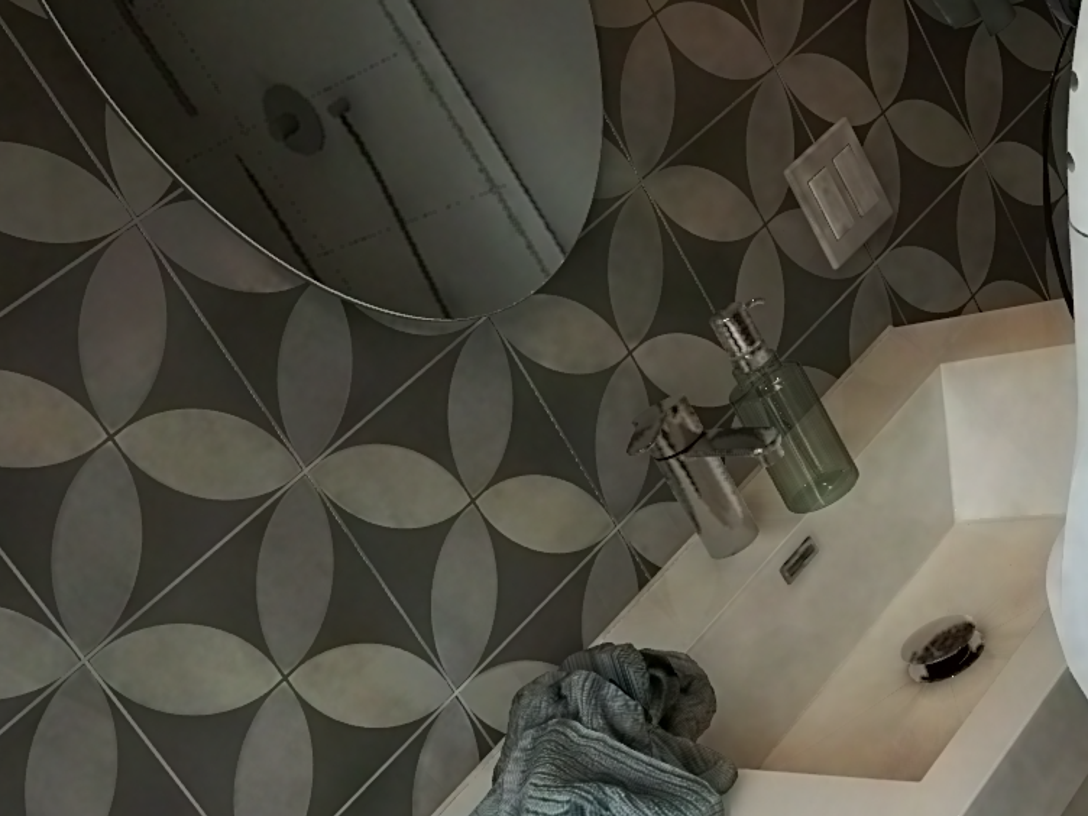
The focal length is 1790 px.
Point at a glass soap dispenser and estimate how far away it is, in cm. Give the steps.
Pixel: (808, 460)
Edges: (723, 306), (831, 504)
Size in pixels = √((831 - 723)² + (504 - 306)²) = 226 px
Actual size ≈ 19.7 cm
Depth = focal length × actual size / size in pixels = 1790 × 19.7 / 226 = 156.0 cm
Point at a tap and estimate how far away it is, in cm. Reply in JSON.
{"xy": [727, 508], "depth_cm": 156.3}
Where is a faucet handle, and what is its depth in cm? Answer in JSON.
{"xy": [663, 428], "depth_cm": 152.5}
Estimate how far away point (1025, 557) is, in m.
1.583
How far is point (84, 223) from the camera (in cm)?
127.9
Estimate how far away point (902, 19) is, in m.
1.888
